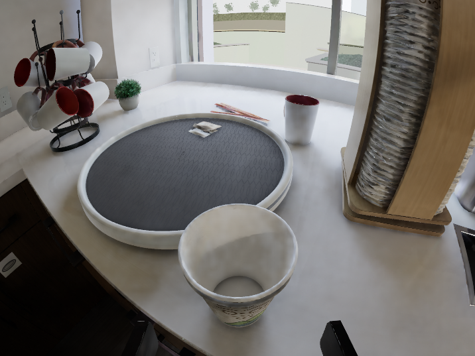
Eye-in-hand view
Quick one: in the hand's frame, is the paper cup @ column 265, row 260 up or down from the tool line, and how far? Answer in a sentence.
The up/down move of the end effector in its own frame that lines it up with the paper cup @ column 265, row 260 is 30 millimeters down.

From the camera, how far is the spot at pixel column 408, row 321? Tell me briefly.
167 millimeters from the camera.

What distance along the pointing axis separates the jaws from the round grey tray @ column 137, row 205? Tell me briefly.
Looks like 225 millimeters.

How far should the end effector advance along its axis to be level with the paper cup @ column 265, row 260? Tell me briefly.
102 millimeters more.

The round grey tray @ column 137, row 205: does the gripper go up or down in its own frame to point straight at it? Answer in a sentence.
In the gripper's own frame, pointing straight at the round grey tray @ column 137, row 205 requires the gripper to move down.

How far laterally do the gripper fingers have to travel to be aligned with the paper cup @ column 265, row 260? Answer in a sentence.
It comes to 27 millimeters right.

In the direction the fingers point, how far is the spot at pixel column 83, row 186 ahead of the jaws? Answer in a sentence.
The spot at pixel column 83, row 186 is 259 millimeters ahead.

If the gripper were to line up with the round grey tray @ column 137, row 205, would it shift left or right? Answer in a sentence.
That's left.

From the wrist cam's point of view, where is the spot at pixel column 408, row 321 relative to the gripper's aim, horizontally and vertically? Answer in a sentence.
Move the gripper 211 millimeters right and 122 millimeters down.

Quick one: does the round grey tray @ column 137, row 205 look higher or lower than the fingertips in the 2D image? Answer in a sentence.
The round grey tray @ column 137, row 205 is higher in the 2D image.

